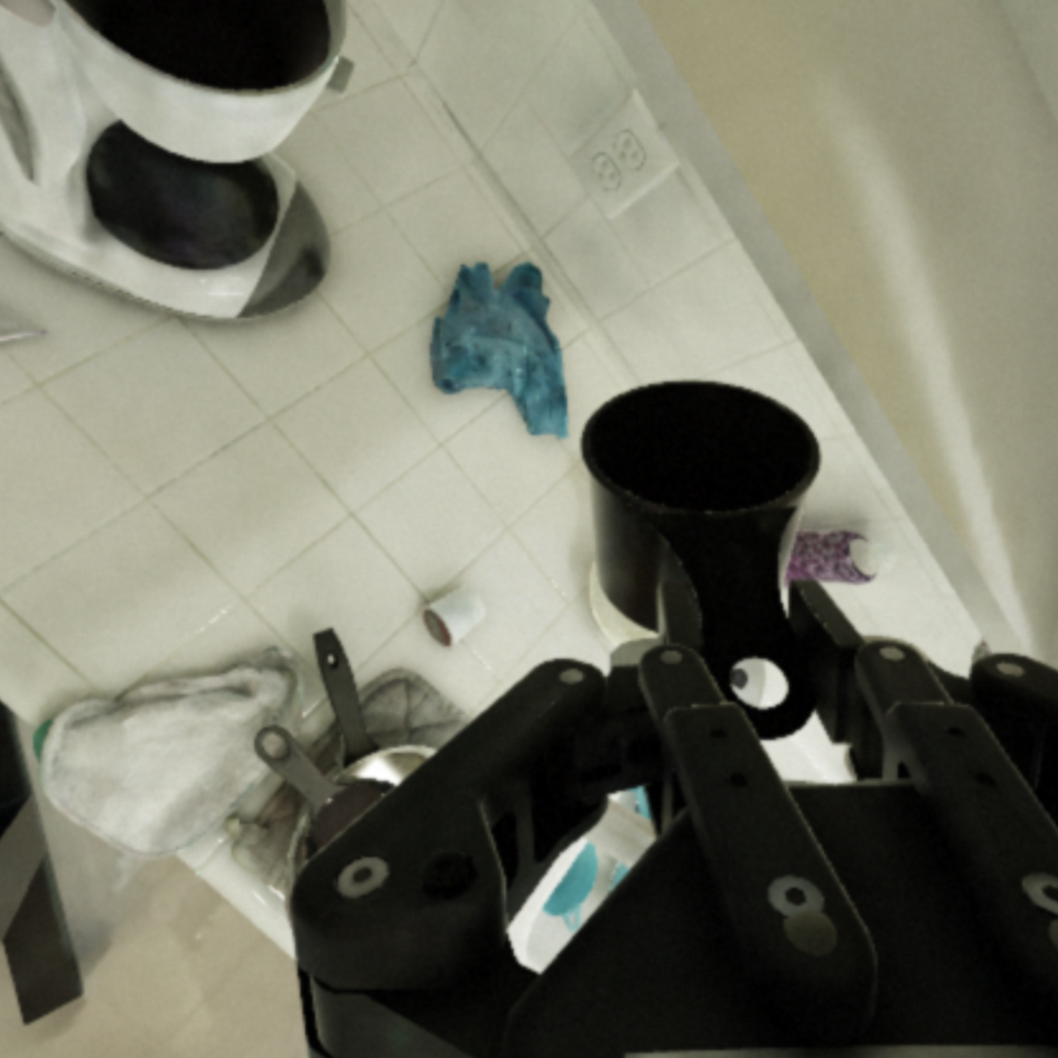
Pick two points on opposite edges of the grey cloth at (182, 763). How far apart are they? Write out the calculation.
Real size ≈ 12.4 cm
Endpoints: (159, 682), (203, 836)
Size in pixels = sqrt((203 - 159)^2 + (836 - 682)^2) = 160 px
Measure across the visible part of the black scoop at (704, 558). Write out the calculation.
Real size ≈ 6.4 cm
Endpoints: (595, 556), (787, 560)
Size in pixels = sqrt((787 - 595)^2 + (560 - 556)^2) = 192 px
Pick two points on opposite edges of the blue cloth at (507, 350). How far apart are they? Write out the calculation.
Real size ≈ 14.1 cm
Endpoints: (429, 350), (561, 350)
Size in pixels = 561 - 429 = 132 px
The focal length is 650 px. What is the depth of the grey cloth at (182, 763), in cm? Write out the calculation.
Depth = focal length * real size / size in pixels = 650 * 12.4 / 160 = 50.4 cm
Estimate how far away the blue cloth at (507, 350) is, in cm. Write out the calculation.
Depth = focal length * real size / size in pixels = 650 * 14.1 / 132 = 69.4 cm
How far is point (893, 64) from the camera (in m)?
0.299
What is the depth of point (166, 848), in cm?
49.3
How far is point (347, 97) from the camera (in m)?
0.670
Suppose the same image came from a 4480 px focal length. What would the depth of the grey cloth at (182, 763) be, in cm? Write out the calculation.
Depth = focal length * real size / size in pixels = 4480 * 12.4 / 160 = 347.2 cm
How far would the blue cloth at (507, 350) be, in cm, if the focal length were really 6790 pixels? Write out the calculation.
Depth = focal length * real size / size in pixels = 6790 * 14.1 / 132 = 725.3 cm
